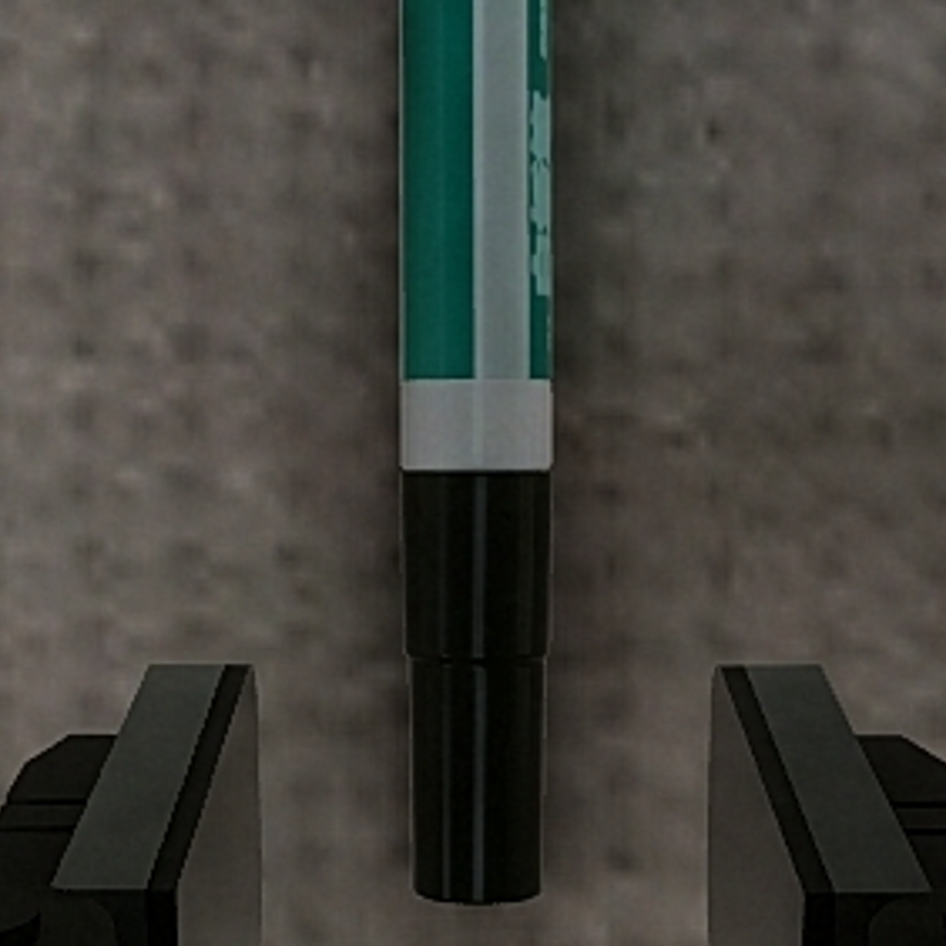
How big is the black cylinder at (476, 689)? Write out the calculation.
Real size ≈ 4.4 cm
Endpoints: (476, 469), (476, 904)
Size in the image = 904 − 469 = 435 px
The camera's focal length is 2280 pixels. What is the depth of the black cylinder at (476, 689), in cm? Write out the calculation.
Depth = focal length × real size ÷ size in the image = 2280 × 4.4 ÷ 435 = 23.1 cm
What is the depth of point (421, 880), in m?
0.233
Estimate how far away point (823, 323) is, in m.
0.246
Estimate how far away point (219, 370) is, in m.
0.247
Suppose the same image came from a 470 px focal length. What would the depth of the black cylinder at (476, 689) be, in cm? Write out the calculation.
Depth = focal length × real size ÷ size in the image = 470 × 4.4 ÷ 435 = 4.8 cm
